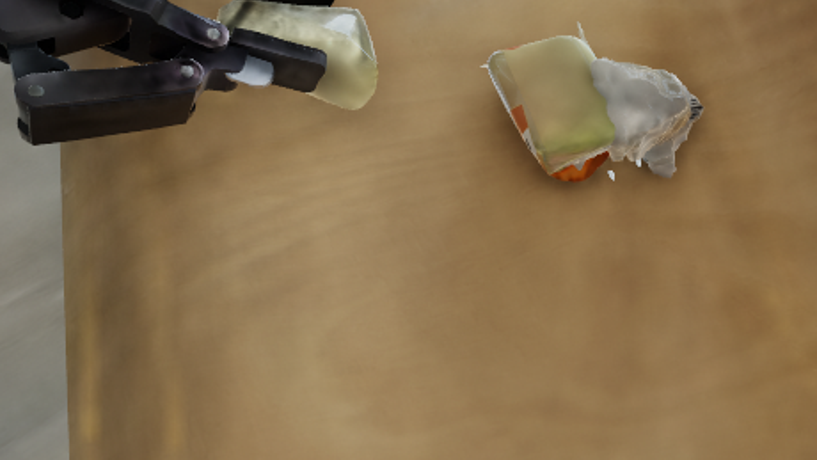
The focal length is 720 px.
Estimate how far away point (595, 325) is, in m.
0.319
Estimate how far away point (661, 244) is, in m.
0.340
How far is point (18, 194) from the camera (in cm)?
91.2
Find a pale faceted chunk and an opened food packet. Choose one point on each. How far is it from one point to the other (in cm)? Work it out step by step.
Pale faceted chunk: at (349, 61), depth ≈ 28.5 cm
Opened food packet: at (617, 116), depth ≈ 29.4 cm
Gap across the image ≈ 11.0 cm
Depth gap = 29.4 - 28.5 = 0.9 cm
Total distance = √(gap across the image² + depth gap²) = √(11.0² + 0.9²) = 11.0 cm
